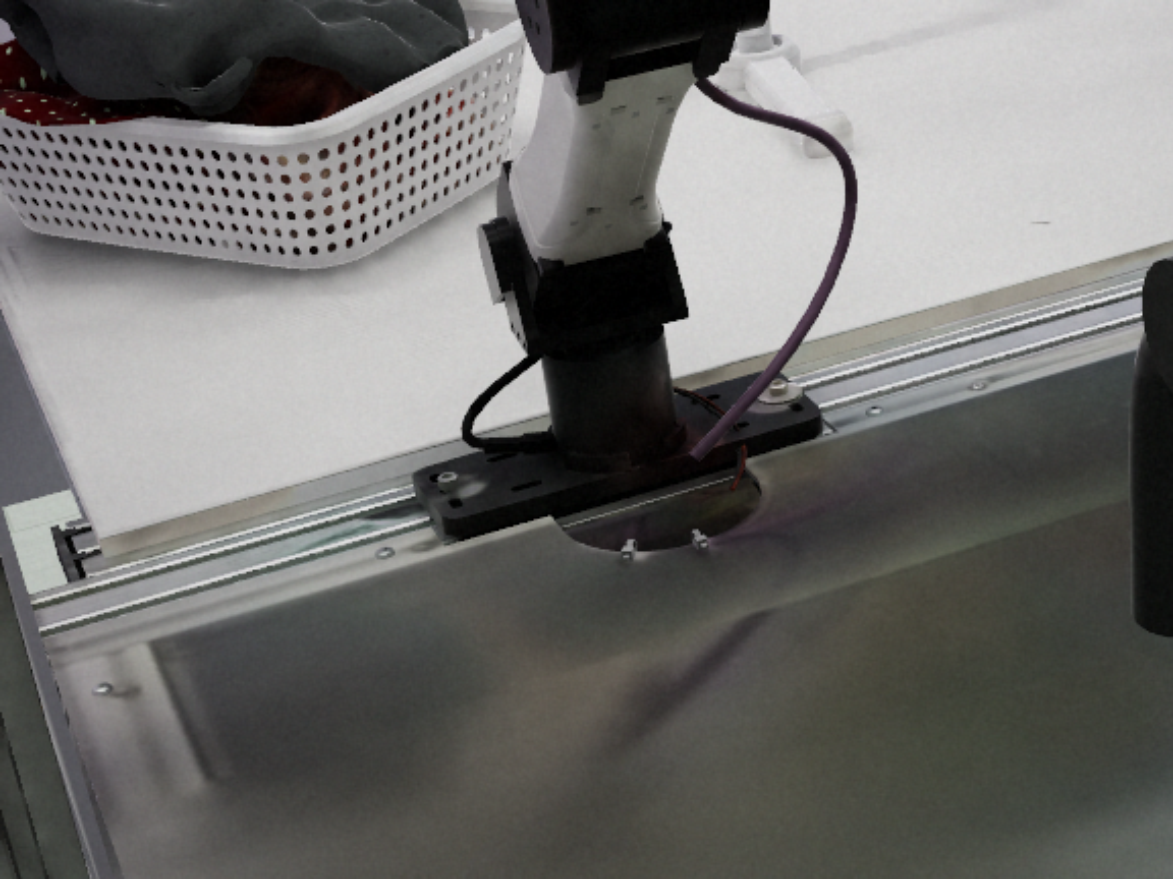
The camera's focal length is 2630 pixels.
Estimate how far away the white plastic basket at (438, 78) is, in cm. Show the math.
Physical size ≈ 33.7 cm
Edges: (25, 225), (517, 103)
Size in pixels = √((517 − 25)² + (225 − 103)²) = 507 px
Depth = focal length × physical size ÷ size in pixels = 2630 × 33.7 ÷ 507 = 174.8 cm
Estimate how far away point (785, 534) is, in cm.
123.3
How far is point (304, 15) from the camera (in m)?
1.596
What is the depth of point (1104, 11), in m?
1.916
